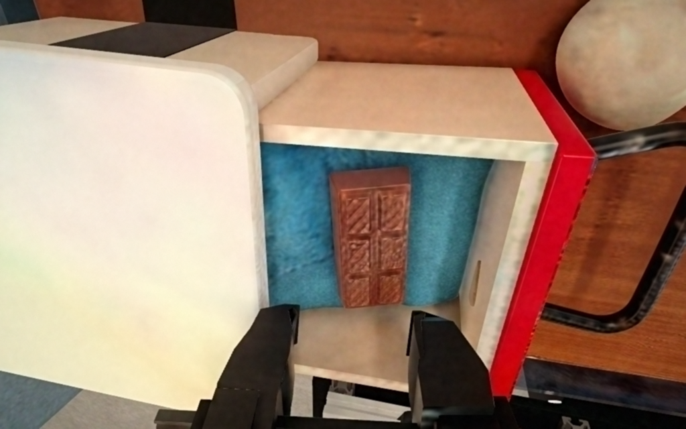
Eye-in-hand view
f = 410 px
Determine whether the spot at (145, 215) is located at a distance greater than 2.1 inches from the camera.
Yes.
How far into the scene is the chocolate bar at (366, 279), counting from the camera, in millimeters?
It's 176 millimeters away.
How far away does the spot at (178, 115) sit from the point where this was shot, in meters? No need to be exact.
The depth is 0.10 meters.
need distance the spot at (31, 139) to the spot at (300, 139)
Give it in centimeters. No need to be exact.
8 centimeters or so.
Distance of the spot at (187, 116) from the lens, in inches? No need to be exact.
Roughly 4 inches from the viewpoint.
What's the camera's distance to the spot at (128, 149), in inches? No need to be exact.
It's 4 inches away.
